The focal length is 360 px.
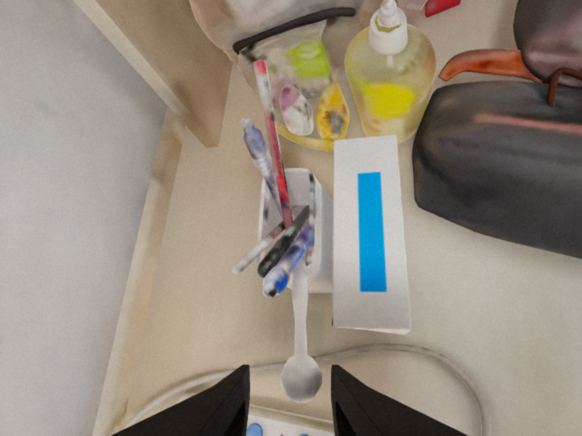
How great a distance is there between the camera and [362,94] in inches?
12.69

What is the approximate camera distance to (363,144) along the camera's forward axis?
288mm

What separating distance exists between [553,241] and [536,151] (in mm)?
72

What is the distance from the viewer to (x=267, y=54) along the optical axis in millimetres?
375

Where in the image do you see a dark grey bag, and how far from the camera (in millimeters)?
(533, 155), 241 millimeters

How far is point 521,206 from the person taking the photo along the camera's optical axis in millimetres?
257

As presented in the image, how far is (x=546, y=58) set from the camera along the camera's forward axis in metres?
0.265

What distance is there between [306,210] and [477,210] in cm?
13.9

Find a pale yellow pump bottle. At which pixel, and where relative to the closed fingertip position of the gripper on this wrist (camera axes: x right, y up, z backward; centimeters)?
[411,76], offset (9.8, 18.0, -14.5)

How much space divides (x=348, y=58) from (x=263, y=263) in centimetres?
19.8

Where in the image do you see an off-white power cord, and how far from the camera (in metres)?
(485, 421), 0.273 metres

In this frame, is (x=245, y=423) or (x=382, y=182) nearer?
(x=245, y=423)

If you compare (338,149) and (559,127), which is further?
(338,149)

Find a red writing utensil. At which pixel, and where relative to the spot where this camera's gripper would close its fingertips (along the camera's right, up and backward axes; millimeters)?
(261,85), offset (-20, 158, -105)

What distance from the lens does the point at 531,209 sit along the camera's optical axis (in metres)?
0.253

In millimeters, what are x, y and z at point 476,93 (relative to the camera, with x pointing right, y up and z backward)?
(143, 96, -280)

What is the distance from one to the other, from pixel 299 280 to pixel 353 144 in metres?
0.130

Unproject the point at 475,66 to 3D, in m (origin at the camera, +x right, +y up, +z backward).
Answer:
(0.148, 0.121, -0.292)

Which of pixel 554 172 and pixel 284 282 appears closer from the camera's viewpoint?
pixel 284 282

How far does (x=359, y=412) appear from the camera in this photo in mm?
96

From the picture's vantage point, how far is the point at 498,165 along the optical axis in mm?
255

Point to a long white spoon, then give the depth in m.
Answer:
(301,384), 0.137 m
